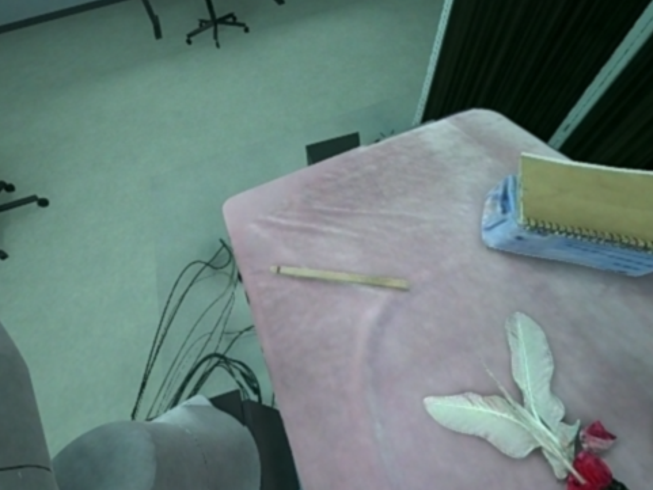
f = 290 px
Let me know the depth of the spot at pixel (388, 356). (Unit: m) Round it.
0.45
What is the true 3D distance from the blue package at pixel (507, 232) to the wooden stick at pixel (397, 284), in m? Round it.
0.18
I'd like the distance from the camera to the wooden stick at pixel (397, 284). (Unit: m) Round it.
0.50
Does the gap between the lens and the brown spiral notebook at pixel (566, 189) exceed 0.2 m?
Yes
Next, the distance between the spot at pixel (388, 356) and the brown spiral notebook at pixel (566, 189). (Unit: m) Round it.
0.36
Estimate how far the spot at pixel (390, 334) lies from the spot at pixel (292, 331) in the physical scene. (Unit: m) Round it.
0.15
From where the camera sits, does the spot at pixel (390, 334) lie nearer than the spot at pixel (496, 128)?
Yes
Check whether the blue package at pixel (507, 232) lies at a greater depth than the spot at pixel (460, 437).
Yes
